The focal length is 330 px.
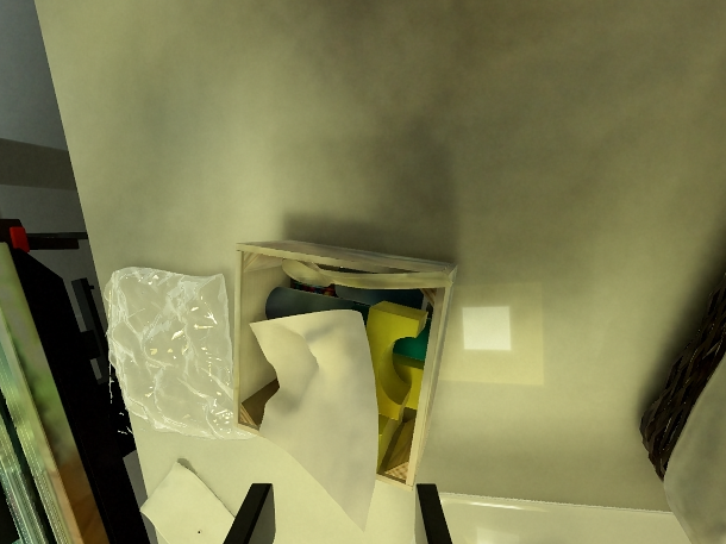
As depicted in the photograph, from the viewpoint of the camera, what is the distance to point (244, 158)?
27.5cm

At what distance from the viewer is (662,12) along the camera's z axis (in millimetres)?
175

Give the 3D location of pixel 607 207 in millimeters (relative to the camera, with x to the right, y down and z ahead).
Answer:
(141, -36, 191)

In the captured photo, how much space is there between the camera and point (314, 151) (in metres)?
0.252

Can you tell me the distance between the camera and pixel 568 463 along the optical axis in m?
0.213

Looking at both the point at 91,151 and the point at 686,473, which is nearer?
the point at 686,473

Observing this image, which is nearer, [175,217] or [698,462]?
[698,462]

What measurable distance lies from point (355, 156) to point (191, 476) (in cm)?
36.7

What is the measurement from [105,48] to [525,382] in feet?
1.462

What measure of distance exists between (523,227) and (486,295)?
4.8 centimetres

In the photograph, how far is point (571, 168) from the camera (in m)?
0.195

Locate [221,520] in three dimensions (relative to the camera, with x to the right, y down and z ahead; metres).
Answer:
(-0.150, 0.268, 0.340)

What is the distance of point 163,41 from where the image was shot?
0.947ft

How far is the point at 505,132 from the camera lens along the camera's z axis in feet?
0.676

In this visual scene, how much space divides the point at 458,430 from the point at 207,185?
0.285 meters

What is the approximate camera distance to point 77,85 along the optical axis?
33.1 centimetres

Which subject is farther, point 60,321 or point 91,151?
point 60,321
